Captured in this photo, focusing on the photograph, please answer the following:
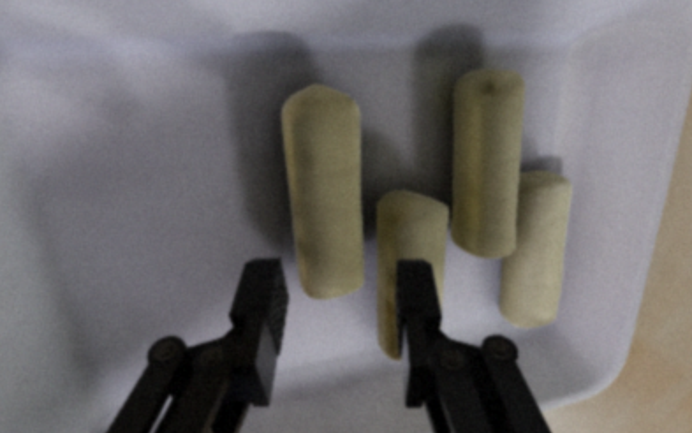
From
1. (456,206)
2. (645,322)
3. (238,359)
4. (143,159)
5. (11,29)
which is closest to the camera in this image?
(238,359)

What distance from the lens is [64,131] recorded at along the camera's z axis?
0.425ft

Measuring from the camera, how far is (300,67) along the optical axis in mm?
140

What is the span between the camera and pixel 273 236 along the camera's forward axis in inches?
6.20

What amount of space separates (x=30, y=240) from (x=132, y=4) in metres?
0.077

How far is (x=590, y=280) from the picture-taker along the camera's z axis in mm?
190

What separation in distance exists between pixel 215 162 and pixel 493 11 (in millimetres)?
102

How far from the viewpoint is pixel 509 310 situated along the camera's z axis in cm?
18.4

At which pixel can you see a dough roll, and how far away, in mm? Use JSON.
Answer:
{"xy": [323, 159], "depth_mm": 127}

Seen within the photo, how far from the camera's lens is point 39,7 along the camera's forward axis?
10.8cm

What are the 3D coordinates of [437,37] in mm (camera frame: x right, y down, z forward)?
(31, -60, 145)

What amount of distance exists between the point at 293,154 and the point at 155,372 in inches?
2.67

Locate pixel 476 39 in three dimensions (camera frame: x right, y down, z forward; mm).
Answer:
(46, -62, 150)

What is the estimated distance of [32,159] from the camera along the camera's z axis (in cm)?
13.0

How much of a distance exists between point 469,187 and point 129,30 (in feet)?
0.373

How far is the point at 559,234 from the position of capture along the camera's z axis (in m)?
0.170

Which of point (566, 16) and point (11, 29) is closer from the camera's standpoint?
point (11, 29)

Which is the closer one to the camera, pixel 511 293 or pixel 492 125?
pixel 492 125
